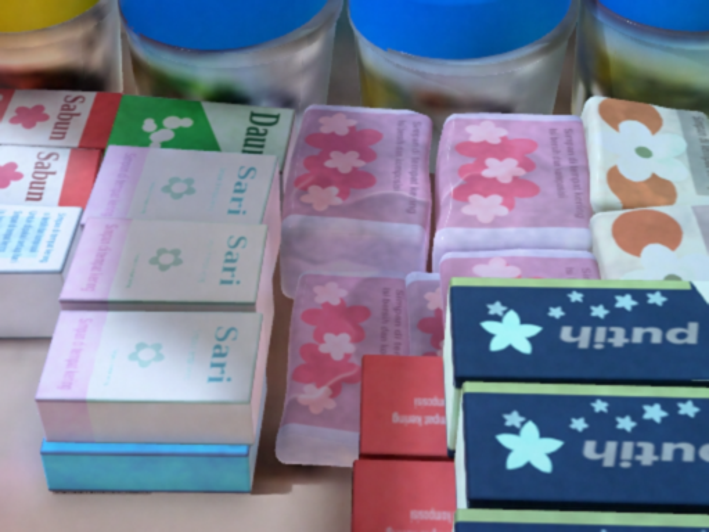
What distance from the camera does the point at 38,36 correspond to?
65.3 centimetres

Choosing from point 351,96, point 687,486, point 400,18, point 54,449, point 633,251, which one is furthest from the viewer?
point 351,96

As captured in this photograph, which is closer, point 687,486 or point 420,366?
point 687,486

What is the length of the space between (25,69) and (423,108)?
0.203m

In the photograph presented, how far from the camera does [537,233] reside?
59.3 centimetres

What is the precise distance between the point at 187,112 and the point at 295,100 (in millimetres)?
58

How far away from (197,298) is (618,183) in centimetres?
20.8

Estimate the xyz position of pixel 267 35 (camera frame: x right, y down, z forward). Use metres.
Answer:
(-0.042, -0.112, 0.642)

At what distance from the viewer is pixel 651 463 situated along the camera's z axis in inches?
14.45

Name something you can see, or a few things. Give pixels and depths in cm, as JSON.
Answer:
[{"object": "dark blue box", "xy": [666, 313], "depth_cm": 40.9}, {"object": "white pink box", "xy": [94, 358], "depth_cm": 51.9}]

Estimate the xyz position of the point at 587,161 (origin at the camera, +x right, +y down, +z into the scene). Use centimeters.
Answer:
(11.2, -5.0, 63.2)

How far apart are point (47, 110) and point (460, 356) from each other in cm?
34.5

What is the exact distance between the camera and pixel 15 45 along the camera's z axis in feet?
2.146

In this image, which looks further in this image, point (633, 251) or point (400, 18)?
point (400, 18)

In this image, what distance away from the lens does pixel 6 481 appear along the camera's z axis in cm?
54.1

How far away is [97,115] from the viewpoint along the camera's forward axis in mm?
662

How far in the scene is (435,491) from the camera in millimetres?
407

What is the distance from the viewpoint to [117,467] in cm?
52.4
